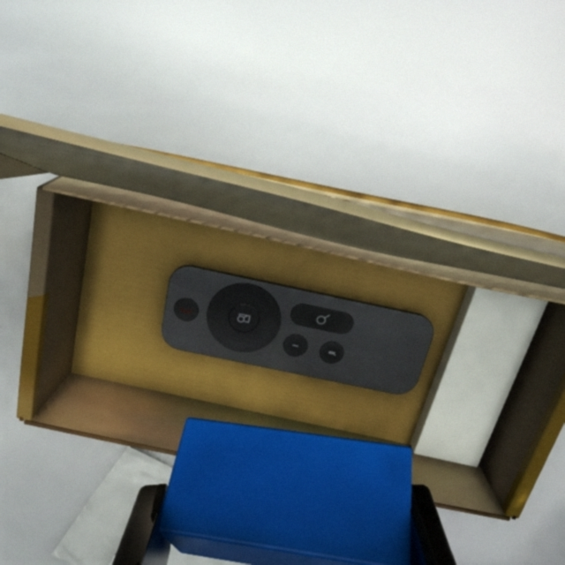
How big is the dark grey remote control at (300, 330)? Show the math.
Actual span ≈ 14.1 cm
Endpoints: (165, 303), (426, 356)
Span in the image = sqrt((426 - 165)^2 + (356 - 303)^2) = 266 px
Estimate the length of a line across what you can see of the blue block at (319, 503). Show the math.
Actual span ≈ 5.8 cm
Endpoints: (168, 483), (410, 516)
Span in the image = sqrt((410 - 168)^2 + (516 - 483)^2) = 244 px
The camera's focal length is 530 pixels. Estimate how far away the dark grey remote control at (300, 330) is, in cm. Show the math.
Distance from the camera = focal length * actual span / span in the image = 530 * 14.1 / 266 = 28.1 cm
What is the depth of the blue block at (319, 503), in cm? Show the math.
Distance from the camera = focal length * actual span / span in the image = 530 * 5.8 / 244 = 12.6 cm
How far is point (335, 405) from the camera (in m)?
0.304
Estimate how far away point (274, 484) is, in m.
0.130
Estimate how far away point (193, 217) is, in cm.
23.0
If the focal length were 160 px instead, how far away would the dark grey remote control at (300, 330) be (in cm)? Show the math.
Distance from the camera = focal length * actual span / span in the image = 160 * 14.1 / 266 = 8.5 cm
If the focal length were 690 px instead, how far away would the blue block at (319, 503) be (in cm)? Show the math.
Distance from the camera = focal length * actual span / span in the image = 690 * 5.8 / 244 = 16.4 cm
